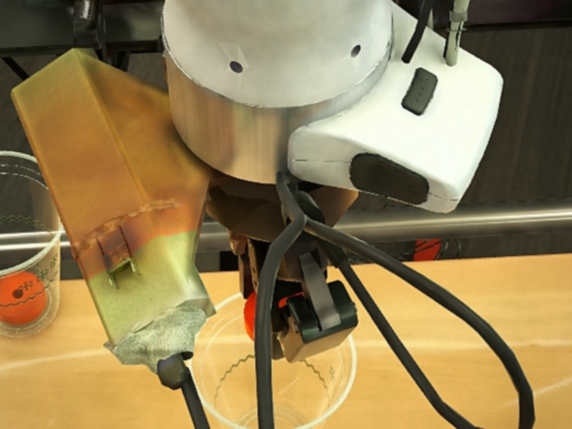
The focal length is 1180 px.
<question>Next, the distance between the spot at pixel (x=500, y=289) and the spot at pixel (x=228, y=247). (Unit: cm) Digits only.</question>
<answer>20.1</answer>
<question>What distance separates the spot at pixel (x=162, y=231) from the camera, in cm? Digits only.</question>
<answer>44.9</answer>
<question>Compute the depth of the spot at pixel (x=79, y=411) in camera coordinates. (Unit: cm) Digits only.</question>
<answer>75.9</answer>
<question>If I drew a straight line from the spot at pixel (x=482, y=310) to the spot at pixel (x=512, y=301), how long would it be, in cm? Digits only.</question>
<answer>2.2</answer>
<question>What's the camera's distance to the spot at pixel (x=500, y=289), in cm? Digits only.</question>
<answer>81.7</answer>
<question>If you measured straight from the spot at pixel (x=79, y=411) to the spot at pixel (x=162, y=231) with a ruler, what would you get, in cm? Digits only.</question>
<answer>34.4</answer>
